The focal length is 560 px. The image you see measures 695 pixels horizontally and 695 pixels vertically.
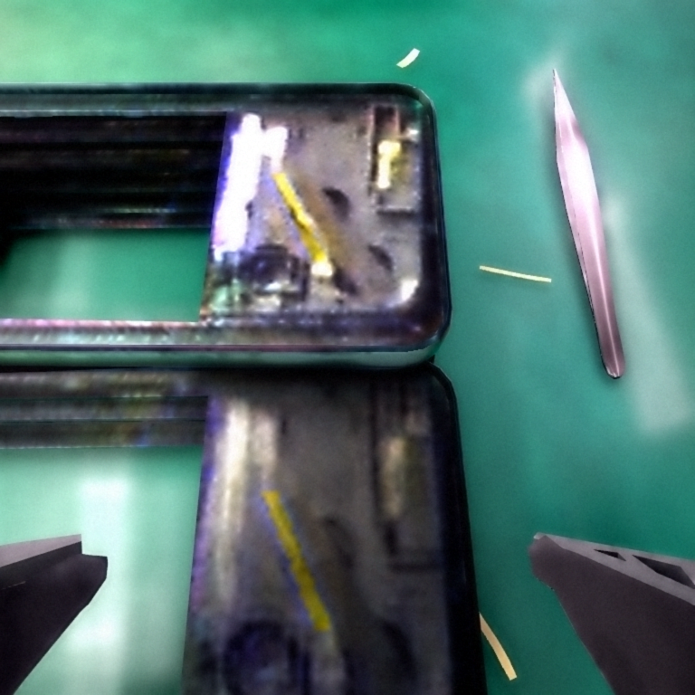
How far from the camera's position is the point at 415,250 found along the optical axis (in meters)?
0.131

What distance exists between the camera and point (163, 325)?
123 millimetres

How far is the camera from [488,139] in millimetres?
218

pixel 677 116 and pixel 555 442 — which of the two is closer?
pixel 555 442

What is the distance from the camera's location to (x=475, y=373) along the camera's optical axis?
0.177 meters

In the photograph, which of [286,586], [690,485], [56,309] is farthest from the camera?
[56,309]

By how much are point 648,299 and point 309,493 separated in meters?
0.138

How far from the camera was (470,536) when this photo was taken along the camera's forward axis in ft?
0.363

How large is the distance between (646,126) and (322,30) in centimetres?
14.2

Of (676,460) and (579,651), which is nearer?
(579,651)

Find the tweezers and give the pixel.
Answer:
[607, 335]

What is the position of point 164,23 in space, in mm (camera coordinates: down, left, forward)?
(-145, 82, 249)

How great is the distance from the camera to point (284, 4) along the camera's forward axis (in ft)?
0.831

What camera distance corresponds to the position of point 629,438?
0.550ft

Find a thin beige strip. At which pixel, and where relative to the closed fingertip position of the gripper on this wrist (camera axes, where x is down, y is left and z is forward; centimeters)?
(490, 637), offset (4.0, -4.3, 5.3)

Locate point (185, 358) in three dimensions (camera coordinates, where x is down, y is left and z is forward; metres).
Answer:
(0.002, 0.035, 0.121)

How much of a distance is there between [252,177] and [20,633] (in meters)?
0.107

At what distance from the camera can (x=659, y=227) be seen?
200mm

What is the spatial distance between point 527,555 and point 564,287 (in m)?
0.089
